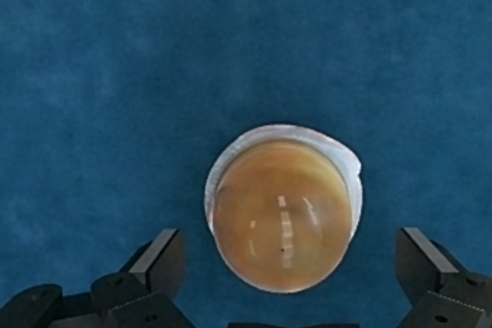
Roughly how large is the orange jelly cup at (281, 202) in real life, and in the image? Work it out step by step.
True size ≈ 8.7 cm
Endpoints: (243, 279), (317, 132)
Size in the image = √((317 − 243)² + (279 − 132)²) = 165 px
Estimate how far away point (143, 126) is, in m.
0.202
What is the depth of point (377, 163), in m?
0.203
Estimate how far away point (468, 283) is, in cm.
9.8
